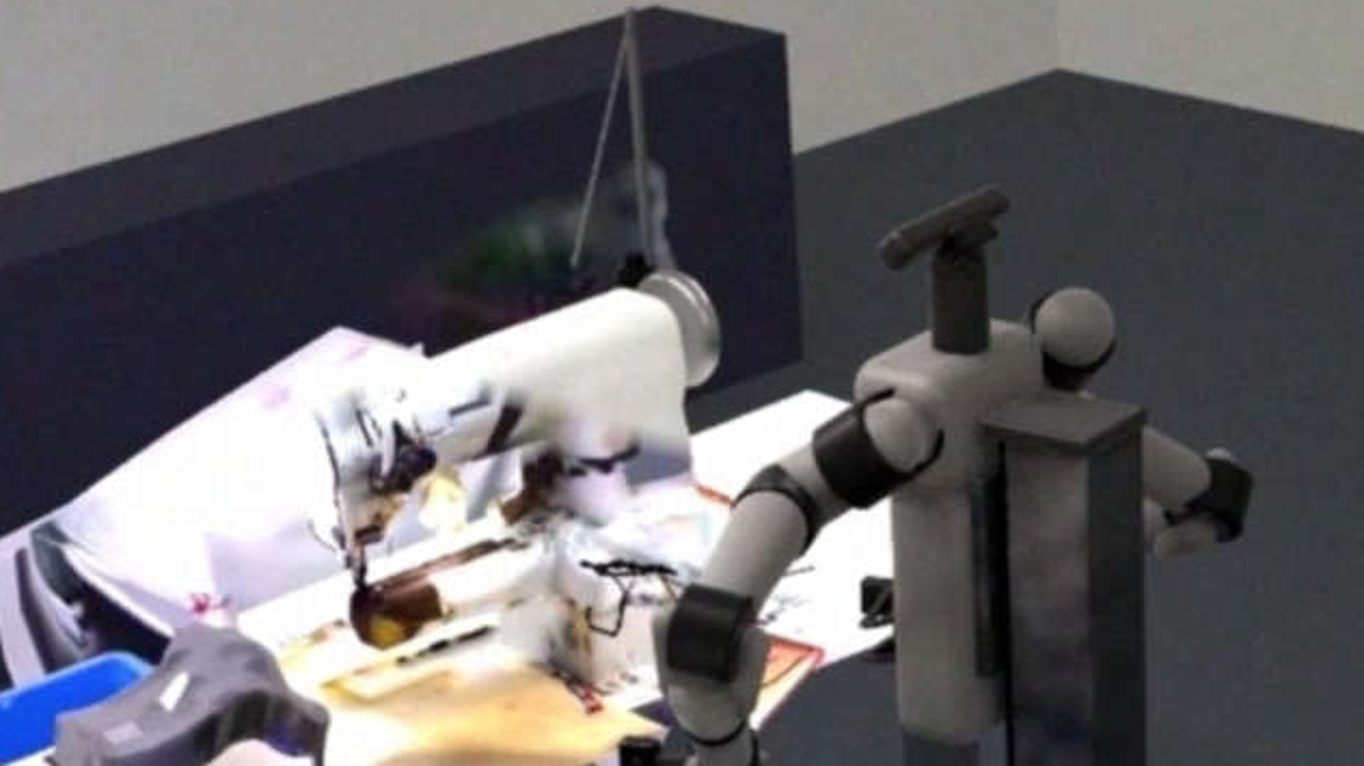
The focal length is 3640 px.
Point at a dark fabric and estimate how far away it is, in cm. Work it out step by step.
Pixel: (113, 745)
Opposite edges: (56, 721), (295, 692)
Span in pixels = sqrt((295 - 56)^2 + (721 - 692)^2) = 241 px
Physical span: about 26.1 cm
Depth = focal length * physical span / span in pixels = 3640 * 26.1 / 241 = 394.2 cm
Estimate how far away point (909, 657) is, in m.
3.764
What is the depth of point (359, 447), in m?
3.923
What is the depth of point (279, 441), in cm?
547.9
